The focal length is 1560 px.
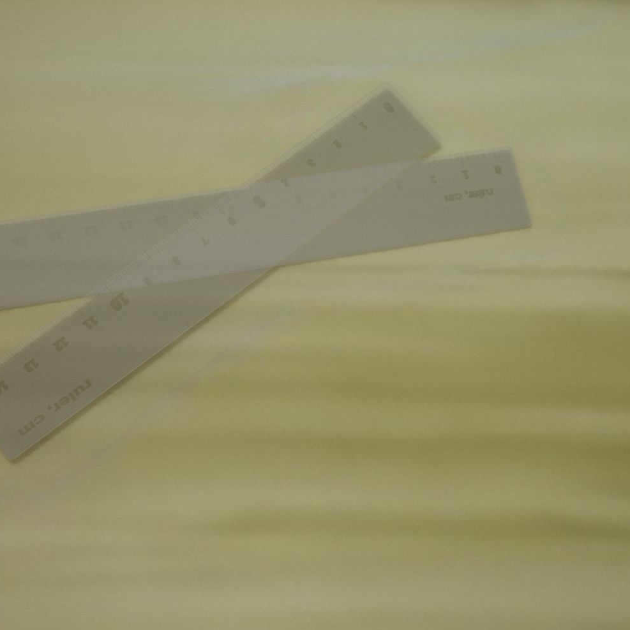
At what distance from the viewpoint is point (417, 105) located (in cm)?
46.8

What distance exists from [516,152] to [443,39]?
43mm

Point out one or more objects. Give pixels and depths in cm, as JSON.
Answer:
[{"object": "clear plastic ruler", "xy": [224, 265], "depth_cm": 43.8}]

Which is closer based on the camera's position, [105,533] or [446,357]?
[105,533]

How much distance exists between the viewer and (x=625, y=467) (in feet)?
1.415

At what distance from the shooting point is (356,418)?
430 millimetres

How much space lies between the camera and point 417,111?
18.39 inches

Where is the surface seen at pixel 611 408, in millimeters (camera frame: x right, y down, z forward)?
(83, 26, 437)

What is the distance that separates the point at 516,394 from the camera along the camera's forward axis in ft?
1.432

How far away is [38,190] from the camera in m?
0.446

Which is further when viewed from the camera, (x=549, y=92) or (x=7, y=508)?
(x=549, y=92)

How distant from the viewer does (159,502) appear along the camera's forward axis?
41.6cm

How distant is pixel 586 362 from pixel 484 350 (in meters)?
0.029

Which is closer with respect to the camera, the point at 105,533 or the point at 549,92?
the point at 105,533

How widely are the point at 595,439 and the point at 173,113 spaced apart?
0.154 meters

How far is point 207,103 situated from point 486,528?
0.149m

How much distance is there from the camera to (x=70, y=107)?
0.457 meters

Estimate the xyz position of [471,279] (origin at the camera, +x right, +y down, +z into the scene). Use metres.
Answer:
(0.045, -0.010, 0.448)
